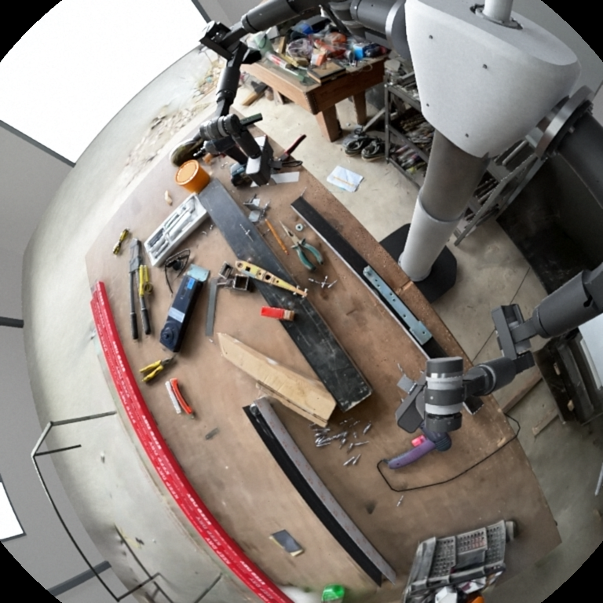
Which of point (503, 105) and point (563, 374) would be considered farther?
point (563, 374)

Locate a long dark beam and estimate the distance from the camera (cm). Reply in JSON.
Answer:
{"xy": [332, 357], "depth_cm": 72.6}

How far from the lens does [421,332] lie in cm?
66.6

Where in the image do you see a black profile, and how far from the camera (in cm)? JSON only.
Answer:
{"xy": [327, 502], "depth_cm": 64.7}

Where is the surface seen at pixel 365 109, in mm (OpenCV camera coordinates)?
(502, -1507, 1664)

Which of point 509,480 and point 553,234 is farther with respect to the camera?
point 553,234

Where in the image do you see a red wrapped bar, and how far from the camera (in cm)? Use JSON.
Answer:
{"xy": [173, 469], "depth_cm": 82.1}

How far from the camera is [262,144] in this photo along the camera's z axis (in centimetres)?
70.1

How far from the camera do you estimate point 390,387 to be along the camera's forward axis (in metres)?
0.710

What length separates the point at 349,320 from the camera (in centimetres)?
77.4

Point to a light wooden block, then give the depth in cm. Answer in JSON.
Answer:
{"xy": [316, 407], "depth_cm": 70.5}

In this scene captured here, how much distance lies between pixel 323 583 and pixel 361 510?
17.97 inches

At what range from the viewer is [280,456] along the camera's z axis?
714 mm

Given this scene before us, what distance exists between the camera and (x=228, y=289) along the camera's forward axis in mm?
903

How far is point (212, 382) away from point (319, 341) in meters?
0.421

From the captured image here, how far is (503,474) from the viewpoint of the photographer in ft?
1.800

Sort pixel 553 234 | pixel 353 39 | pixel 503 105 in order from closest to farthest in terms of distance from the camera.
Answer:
1. pixel 503 105
2. pixel 553 234
3. pixel 353 39

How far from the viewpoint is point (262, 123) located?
2.115m

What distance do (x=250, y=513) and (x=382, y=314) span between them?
859 mm

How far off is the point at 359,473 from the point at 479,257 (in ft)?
4.909

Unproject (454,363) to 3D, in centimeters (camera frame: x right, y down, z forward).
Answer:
(20.3, 8.2, 30.4)
